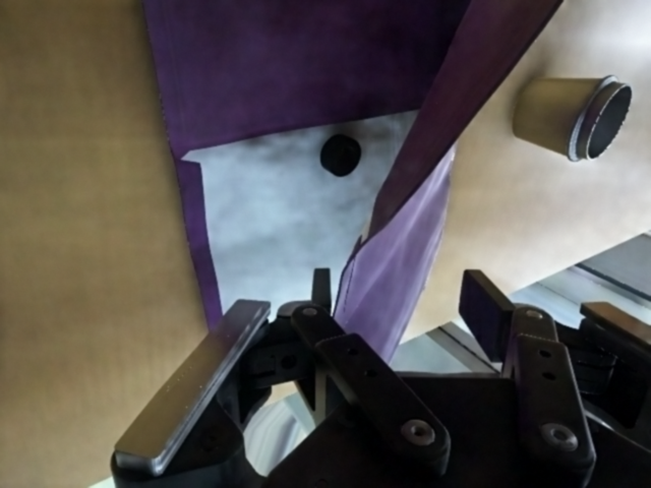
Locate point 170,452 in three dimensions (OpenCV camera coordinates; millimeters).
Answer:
(-28, 38, 68)

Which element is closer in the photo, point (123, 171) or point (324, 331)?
point (324, 331)

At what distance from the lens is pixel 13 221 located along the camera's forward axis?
6.47 inches

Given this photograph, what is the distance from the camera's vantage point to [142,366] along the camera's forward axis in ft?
0.791

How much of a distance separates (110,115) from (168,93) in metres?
0.027

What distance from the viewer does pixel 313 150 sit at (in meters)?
0.239

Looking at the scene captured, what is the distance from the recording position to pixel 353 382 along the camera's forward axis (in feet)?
0.271

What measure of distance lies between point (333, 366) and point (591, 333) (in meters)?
0.081

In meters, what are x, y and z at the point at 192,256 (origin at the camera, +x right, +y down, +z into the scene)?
(-0.078, 0.007, 0.221)

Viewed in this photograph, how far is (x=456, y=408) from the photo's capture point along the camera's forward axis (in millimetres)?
84

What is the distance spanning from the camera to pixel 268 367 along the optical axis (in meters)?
0.116

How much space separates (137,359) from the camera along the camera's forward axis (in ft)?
0.775

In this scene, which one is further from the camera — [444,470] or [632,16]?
[632,16]

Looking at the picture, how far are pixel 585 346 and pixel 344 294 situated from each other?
8.1cm

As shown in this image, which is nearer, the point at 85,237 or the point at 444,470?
the point at 444,470

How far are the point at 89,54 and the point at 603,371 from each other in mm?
218

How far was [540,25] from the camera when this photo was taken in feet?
0.262
